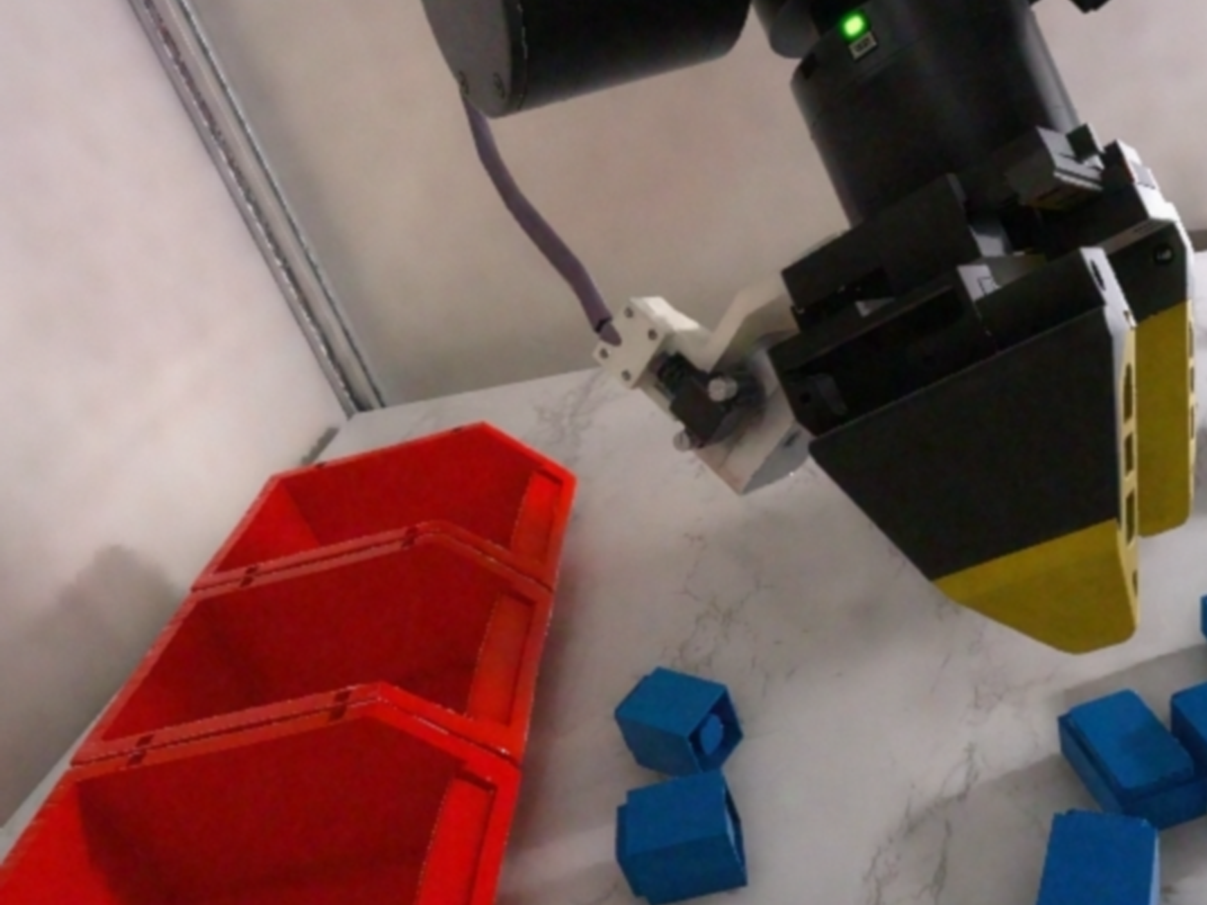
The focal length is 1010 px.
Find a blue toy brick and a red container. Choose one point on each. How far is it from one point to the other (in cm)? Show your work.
Blue toy brick: at (694, 840), depth ≈ 36.4 cm
Red container: at (514, 496), depth ≈ 62.2 cm
Offset in the image plane ≈ 17.7 cm
Depth offset = 62.2 − 36.4 = 25.8 cm
Straight-line distance = √(offset in the image plane² + depth offset²) = √(17.7² + 25.8²) = 31.3 cm
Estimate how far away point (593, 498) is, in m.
0.655
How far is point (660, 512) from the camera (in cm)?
61.9
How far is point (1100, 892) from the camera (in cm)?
30.7
